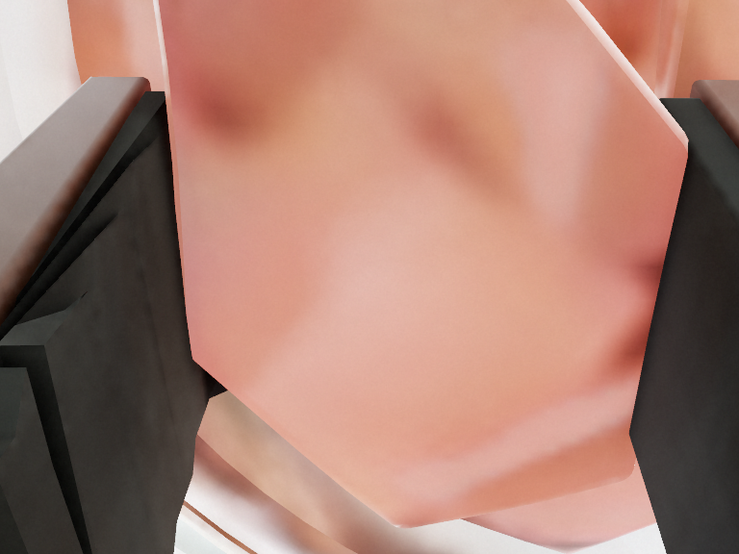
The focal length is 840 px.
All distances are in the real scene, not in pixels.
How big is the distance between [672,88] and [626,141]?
0.114 feet

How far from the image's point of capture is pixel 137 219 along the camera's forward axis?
0.166 ft

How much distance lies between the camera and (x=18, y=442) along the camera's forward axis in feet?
0.111

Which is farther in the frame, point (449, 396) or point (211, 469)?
point (211, 469)

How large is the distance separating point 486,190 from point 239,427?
0.203 feet

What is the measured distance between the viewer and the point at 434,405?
6.6cm

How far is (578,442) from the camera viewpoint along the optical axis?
0.067 metres

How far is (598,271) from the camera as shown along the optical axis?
0.190ft

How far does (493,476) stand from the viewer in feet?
0.227

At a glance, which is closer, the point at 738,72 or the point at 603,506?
the point at 738,72

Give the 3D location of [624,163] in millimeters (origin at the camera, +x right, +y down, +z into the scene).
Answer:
(16, -7, 53)

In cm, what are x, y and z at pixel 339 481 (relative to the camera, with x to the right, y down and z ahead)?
(-0.3, 1.7, 7.1)

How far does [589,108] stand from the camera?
5.1 cm

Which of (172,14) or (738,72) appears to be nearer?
(172,14)

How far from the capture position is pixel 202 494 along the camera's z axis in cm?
10.2

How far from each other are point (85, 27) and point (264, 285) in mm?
46
